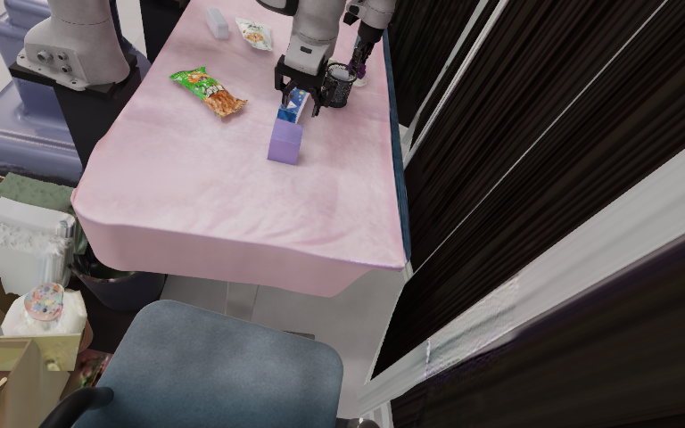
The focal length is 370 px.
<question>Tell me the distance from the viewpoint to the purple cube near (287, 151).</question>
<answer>88.0 centimetres</answer>
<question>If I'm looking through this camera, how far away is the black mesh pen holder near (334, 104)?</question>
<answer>109.7 centimetres</answer>
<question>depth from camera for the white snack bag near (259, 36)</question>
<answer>114.5 centimetres</answer>
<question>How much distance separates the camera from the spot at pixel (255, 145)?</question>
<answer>92.2 centimetres</answer>
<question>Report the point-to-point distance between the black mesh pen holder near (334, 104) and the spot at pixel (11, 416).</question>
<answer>112.5 centimetres</answer>
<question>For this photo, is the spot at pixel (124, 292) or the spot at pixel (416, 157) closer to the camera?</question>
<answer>The spot at pixel (124, 292)</answer>
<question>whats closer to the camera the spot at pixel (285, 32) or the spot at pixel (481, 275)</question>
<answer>The spot at pixel (481, 275)</answer>
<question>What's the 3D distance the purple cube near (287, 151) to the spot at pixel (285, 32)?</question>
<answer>62.6 centimetres</answer>
